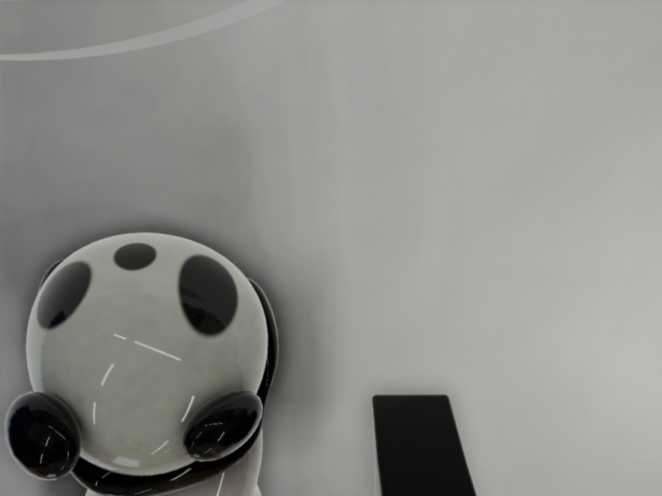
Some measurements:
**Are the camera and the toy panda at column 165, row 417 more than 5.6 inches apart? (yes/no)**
no

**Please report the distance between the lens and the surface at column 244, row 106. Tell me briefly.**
Looks like 2.9 inches.

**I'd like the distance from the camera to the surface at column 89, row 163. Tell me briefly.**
3.0 inches from the camera.

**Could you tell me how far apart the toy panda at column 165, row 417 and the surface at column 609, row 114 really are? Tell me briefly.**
~2.0 inches

